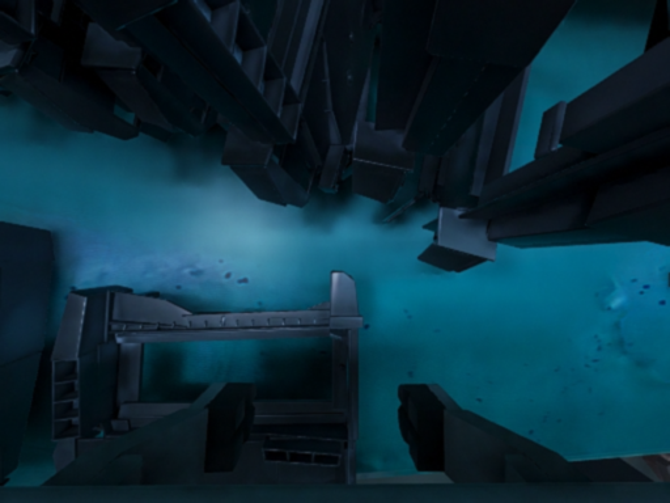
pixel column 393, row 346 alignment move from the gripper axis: 5.7 cm to the right / 1.6 cm down
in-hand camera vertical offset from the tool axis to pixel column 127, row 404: 3.4 cm down
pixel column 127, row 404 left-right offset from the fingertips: 12.6 cm to the left
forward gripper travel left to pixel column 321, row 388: 9.9 cm
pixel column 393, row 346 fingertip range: 11.6 cm
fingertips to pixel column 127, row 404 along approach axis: 5.7 cm
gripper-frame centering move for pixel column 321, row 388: 0.5 cm to the left / 5.0 cm down
